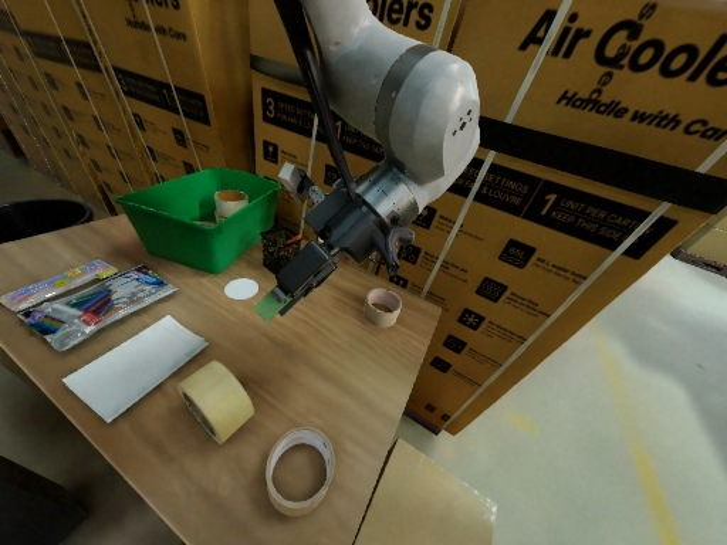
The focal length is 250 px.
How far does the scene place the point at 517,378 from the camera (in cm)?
73.6

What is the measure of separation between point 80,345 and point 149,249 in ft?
0.85

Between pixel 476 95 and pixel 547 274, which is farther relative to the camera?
pixel 547 274

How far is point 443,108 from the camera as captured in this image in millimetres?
217

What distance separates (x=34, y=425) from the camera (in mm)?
877

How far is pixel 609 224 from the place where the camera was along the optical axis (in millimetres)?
478

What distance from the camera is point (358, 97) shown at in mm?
255

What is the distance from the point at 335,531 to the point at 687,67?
79.1 cm

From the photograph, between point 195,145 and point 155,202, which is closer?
point 155,202

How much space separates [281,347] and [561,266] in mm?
617

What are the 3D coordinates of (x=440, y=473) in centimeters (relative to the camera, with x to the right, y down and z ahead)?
(18.9, 49.0, 61.6)

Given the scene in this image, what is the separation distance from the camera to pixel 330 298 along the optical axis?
0.64 meters

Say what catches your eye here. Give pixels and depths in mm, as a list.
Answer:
- green plastic box (185,205): 704 mm
- large pen pack (128,297): 498 mm
- yellowish tape roll (225,395): 328 mm
- small pastel pen pack (80,277): 524 mm

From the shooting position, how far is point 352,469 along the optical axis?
0.37 m

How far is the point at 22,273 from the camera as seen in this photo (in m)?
0.52

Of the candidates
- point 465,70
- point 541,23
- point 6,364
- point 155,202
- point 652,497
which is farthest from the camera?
point 652,497

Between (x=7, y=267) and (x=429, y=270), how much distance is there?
0.94m

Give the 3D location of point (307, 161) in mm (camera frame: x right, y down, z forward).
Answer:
(-166, -329, 745)
